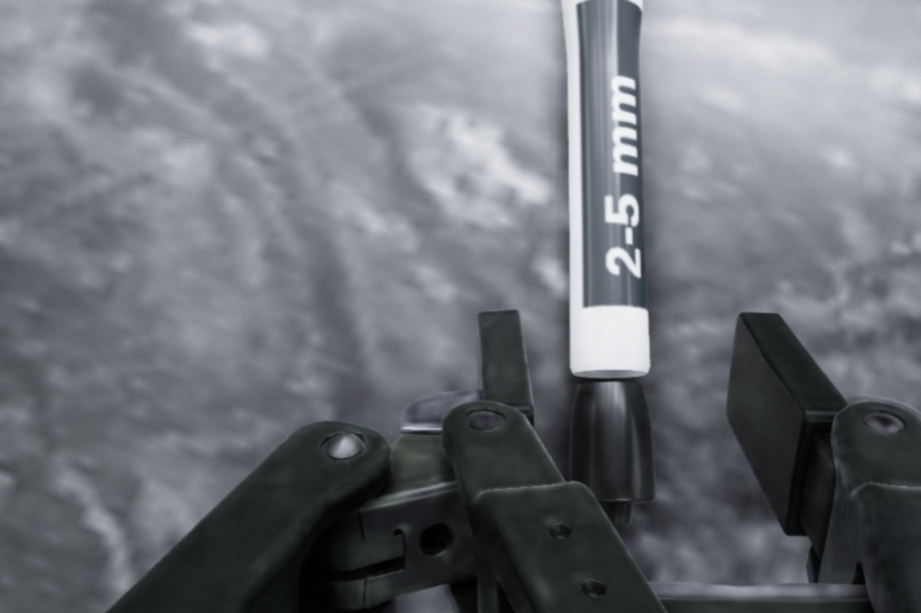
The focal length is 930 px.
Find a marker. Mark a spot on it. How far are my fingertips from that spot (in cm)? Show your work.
Where the fingertips would meet: at (621, 355), depth: about 16.9 cm
Marker: at (602, 125), depth: about 18.2 cm
Forward = object depth - fingertip depth = 18.2 - 16.9 = 1.3 cm
Right of the fingertips: about -0.1 cm
Down from the fingertips: about -4.4 cm
Straight-line distance = sqrt(forward^2 + right^2 + down^2) = sqrt(1.3^2 + (-0.1)^2 + (-4.4)^2) = 4.6 cm
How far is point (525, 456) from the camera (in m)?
0.113
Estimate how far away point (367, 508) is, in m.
0.116
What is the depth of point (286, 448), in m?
0.116
